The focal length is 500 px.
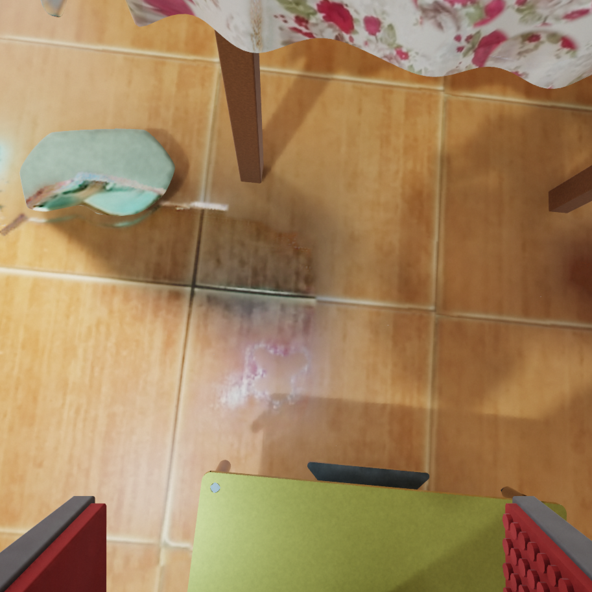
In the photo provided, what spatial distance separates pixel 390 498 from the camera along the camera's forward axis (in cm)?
68.6

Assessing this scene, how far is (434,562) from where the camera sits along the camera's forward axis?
678 mm

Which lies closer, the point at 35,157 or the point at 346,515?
the point at 346,515

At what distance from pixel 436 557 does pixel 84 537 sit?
27.27 inches

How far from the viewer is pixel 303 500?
2.232 feet

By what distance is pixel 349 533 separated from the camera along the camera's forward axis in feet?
2.224

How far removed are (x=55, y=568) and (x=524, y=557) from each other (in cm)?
8.6

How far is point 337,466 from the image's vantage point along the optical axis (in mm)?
819

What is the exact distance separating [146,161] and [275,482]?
0.613 metres

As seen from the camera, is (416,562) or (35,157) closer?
(416,562)

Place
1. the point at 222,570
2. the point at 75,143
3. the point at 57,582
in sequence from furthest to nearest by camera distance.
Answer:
the point at 75,143, the point at 222,570, the point at 57,582

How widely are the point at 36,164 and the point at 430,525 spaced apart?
0.888 meters

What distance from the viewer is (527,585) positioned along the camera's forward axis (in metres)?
0.098

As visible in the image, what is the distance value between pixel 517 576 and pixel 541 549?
14 mm

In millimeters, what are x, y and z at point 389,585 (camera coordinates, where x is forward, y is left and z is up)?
(672, -123, -380)

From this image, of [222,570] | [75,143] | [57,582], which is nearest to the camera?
[57,582]

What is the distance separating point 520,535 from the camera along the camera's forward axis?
98mm

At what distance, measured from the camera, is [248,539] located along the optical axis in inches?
26.42

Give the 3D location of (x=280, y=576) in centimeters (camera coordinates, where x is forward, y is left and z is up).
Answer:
(66.7, 2.0, -36.4)

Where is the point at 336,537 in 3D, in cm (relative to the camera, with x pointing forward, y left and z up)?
(67.6, -5.3, -31.9)

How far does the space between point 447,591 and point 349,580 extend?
0.428ft

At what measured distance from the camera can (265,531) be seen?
67.3 cm

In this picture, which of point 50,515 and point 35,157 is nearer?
point 50,515
